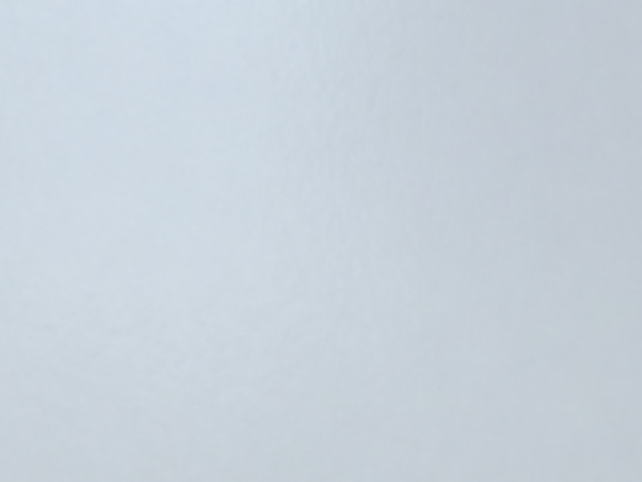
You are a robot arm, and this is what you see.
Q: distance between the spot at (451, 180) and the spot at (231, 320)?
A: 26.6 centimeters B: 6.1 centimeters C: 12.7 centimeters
B
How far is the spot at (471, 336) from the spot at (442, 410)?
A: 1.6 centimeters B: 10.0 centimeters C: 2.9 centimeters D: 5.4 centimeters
A
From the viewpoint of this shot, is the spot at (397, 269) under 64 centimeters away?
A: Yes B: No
A
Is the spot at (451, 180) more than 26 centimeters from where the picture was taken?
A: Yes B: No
A
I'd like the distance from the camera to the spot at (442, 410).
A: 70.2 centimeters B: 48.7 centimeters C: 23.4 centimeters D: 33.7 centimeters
D
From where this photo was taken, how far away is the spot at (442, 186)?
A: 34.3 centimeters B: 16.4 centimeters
A
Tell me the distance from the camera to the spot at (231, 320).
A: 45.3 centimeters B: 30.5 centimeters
B
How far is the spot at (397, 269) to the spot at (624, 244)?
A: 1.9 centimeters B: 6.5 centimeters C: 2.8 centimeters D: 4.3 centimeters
B
